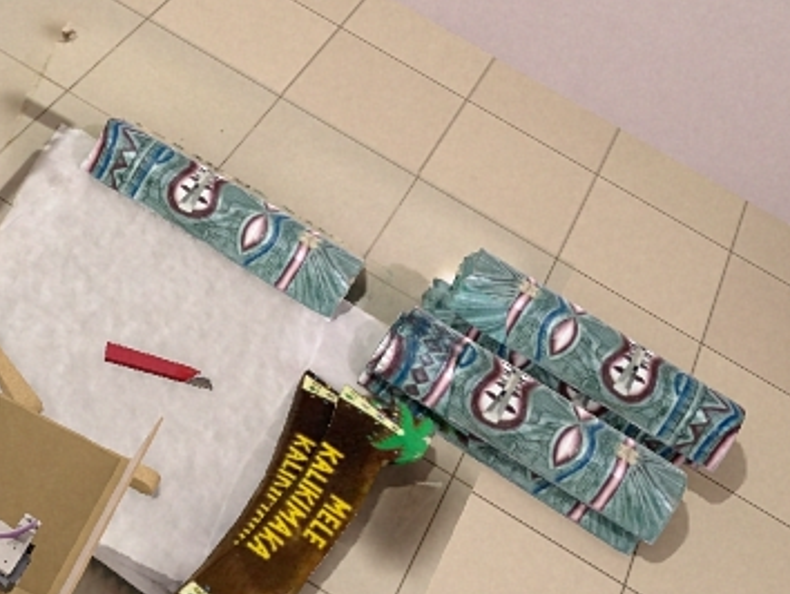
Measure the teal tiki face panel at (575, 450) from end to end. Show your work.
True size ≈ 49.4 cm
Opposite edges: (394, 339), (673, 511)
Size in pixels = √((673 - 394)² + (511 - 339)²) = 328 px
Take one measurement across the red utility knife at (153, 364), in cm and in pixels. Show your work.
True size ≈ 16.6 cm
Opposite edges: (104, 351), (209, 379)
Size in pixels = √((209 - 104)² + (379 - 351)²) = 109 px
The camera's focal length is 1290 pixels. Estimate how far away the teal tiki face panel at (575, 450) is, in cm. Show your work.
Depth = focal length · true size / size in pixels = 1290 · 49.4 / 328 = 194.3 cm
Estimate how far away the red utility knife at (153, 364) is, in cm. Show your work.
Depth = focal length · true size / size in pixels = 1290 · 16.6 / 109 = 196.5 cm
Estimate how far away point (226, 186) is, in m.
2.171
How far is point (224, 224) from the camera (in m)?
2.149
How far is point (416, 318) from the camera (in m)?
2.039
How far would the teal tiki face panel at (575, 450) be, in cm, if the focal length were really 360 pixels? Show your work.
Depth = focal length · true size / size in pixels = 360 · 49.4 / 328 = 54.2 cm
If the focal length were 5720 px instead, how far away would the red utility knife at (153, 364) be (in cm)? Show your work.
Depth = focal length · true size / size in pixels = 5720 · 16.6 / 109 = 871.1 cm
